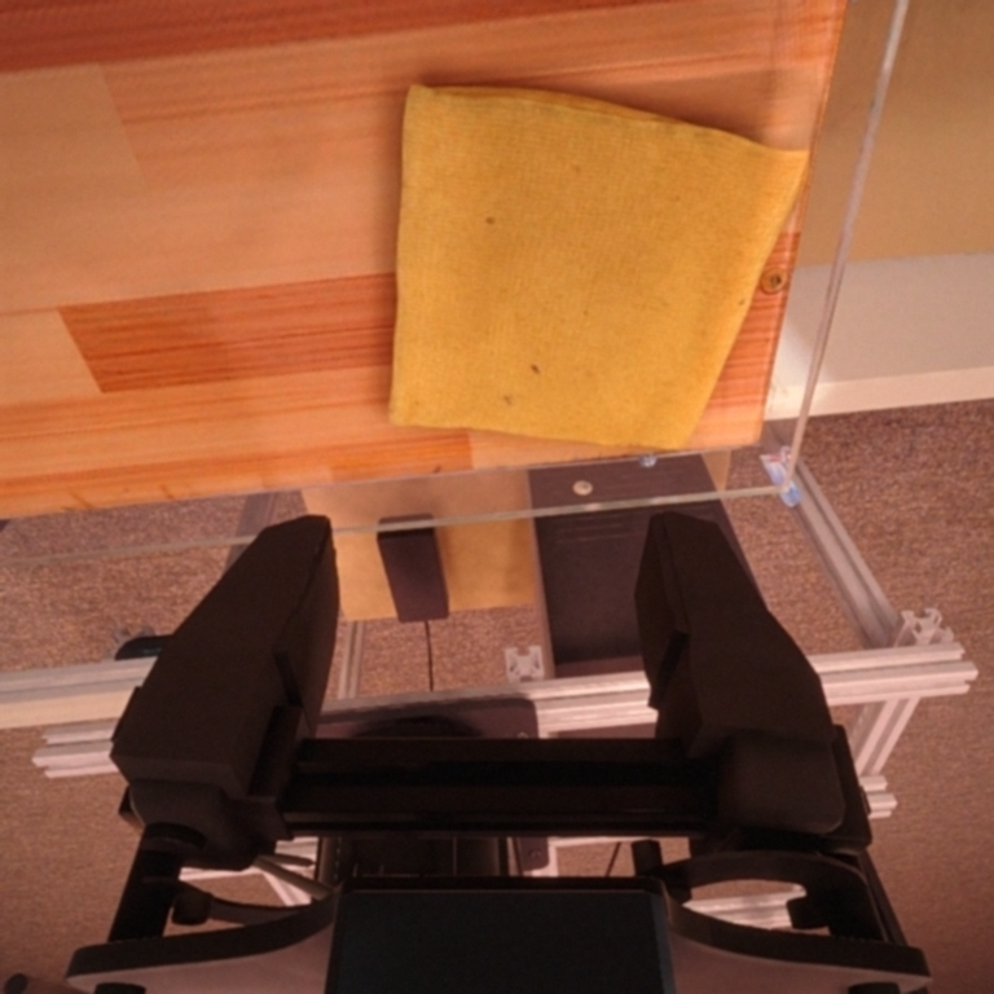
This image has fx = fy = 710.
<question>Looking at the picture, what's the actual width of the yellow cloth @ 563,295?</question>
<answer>approx. 0.103 metres</answer>
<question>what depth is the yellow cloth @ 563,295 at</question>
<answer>approx. 0.204 metres</answer>
